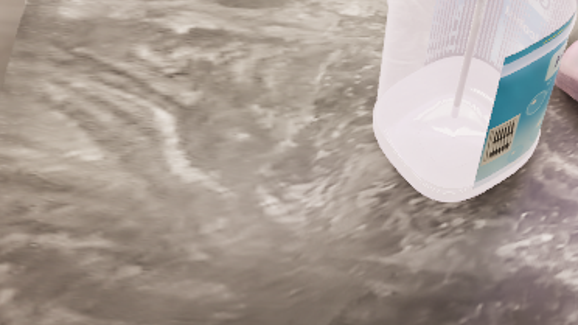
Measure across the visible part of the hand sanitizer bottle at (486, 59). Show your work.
Actual size: about 11.9 cm
Opposite edges: (384, 42), (557, 71)
Size in pixels = sqrt((557 - 384)^2 + (71 - 42)^2) = 175 px
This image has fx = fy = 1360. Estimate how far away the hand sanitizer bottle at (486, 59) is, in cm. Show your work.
Depth = focal length * actual size / size in pixels = 1360 * 11.9 / 175 = 92.5 cm
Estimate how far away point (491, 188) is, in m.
1.018
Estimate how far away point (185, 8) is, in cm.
110.3
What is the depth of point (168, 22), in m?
1.095
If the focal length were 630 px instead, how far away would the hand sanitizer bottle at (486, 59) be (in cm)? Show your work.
Depth = focal length * actual size / size in pixels = 630 * 11.9 / 175 = 42.8 cm
